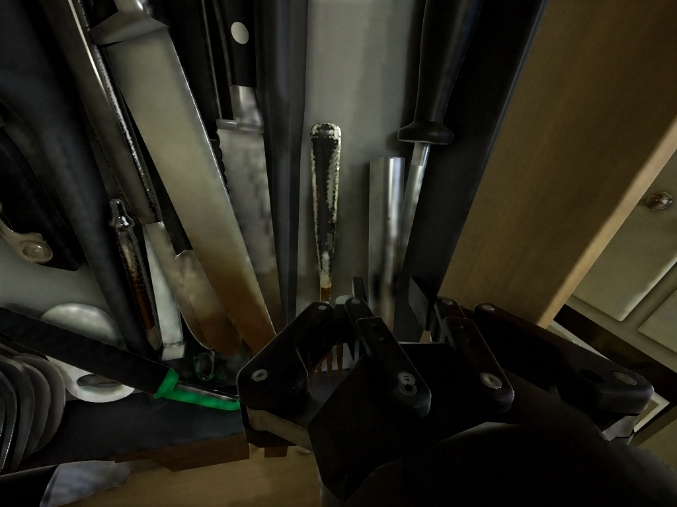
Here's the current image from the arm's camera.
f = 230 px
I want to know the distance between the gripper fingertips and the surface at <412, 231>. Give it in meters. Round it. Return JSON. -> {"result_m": 0.05}
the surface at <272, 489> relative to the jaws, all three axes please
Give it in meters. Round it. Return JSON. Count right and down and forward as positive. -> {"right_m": -0.11, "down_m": 0.27, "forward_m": 0.02}
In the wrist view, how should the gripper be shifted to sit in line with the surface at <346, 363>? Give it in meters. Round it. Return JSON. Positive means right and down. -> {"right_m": -0.03, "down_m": 0.11}
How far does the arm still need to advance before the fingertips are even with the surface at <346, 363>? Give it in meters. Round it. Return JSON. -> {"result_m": 0.05}
